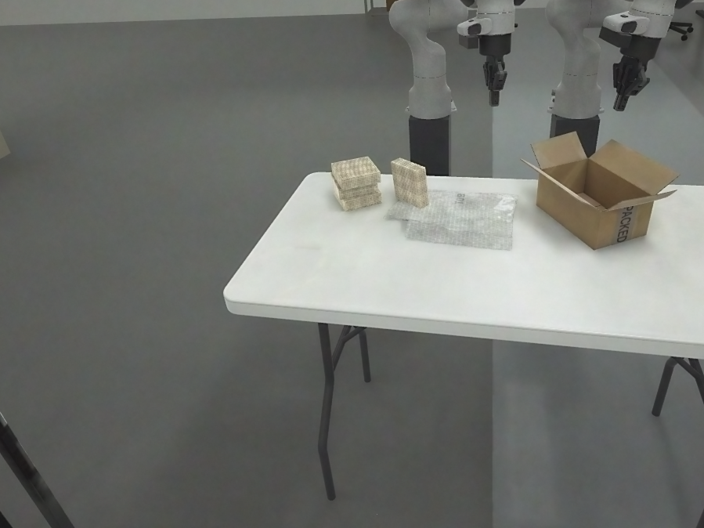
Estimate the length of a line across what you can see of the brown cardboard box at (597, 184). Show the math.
Real span ≈ 31.7 cm
Endpoints: (535, 142), (649, 220)
Apparent span = √((649 − 535)² + (220 − 142)²) = 138 px
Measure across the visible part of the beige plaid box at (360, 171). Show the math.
Real span ≈ 11.0 cm
Endpoints: (335, 177), (378, 168)
Apparent span = √((378 − 335)² + (177 − 168)²) = 44 px
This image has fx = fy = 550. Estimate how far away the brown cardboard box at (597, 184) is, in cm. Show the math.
Depth = focal length × real span ÷ apparent span = 550 × 31.7 ÷ 138 = 126.3 cm
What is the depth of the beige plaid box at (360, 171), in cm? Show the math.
Depth = focal length × real span ÷ apparent span = 550 × 11.0 ÷ 44 = 137.5 cm
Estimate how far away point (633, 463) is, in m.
1.596
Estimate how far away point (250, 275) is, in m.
1.188
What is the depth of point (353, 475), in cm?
161.9
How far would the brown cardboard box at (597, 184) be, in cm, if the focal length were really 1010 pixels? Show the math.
Depth = focal length × real span ÷ apparent span = 1010 × 31.7 ÷ 138 = 232.0 cm
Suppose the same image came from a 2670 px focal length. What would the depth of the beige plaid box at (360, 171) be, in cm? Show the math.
Depth = focal length × real span ÷ apparent span = 2670 × 11.0 ÷ 44 = 667.5 cm
